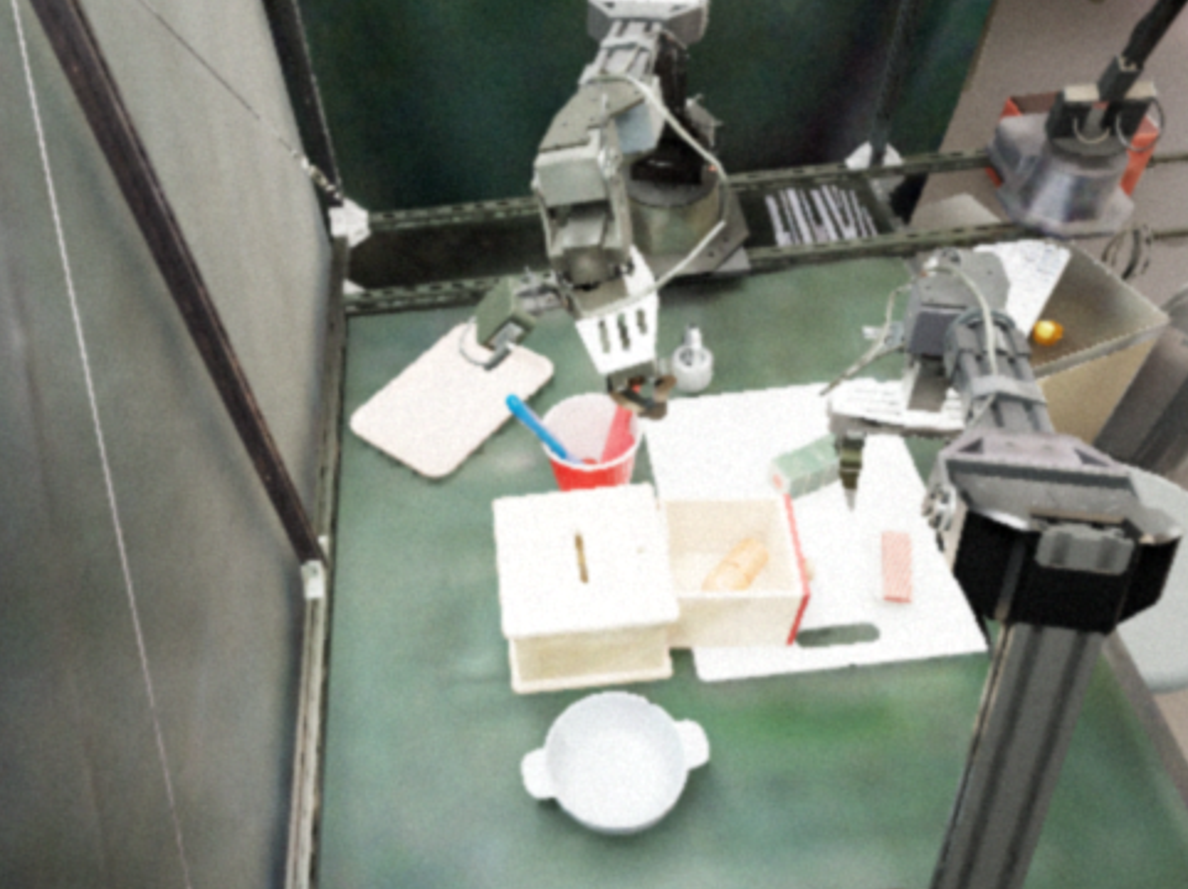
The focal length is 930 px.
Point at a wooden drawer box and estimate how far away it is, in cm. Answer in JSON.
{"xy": [566, 586], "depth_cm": 81.1}
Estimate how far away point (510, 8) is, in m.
1.147
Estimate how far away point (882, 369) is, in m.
1.093
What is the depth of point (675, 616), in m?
0.786
